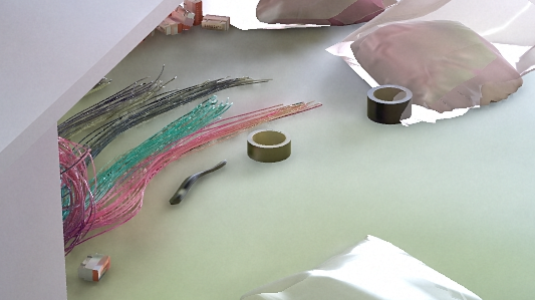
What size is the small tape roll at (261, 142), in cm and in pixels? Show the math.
True size ~ 4.7 cm
Opposite edges: (246, 145), (290, 145)
Size in the image = 290 - 246 = 44 px
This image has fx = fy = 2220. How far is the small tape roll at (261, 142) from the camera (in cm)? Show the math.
Depth = focal length * true size / size in the image = 2220 * 4.7 / 44 = 237.1 cm
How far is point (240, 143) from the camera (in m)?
2.430
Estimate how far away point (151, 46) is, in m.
2.672
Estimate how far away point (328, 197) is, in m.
2.316
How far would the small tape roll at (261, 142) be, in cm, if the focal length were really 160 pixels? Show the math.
Depth = focal length * true size / size in the image = 160 * 4.7 / 44 = 17.1 cm
